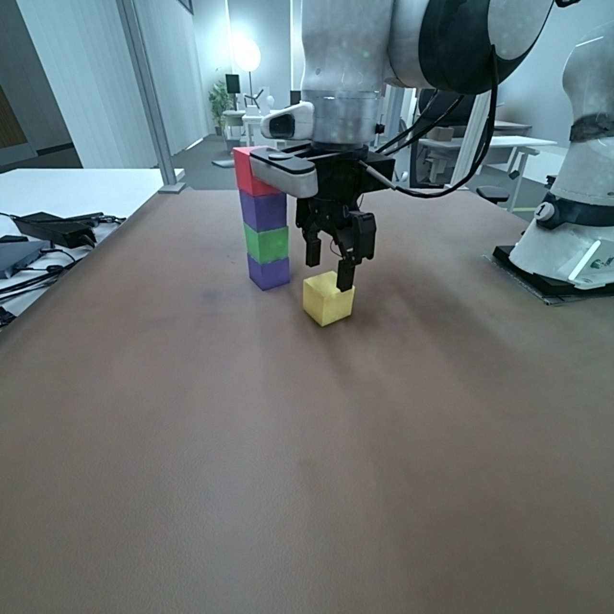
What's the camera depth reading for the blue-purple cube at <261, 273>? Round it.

Roughly 53 cm

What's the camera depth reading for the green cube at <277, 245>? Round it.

Roughly 52 cm

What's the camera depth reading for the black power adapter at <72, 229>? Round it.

Roughly 70 cm

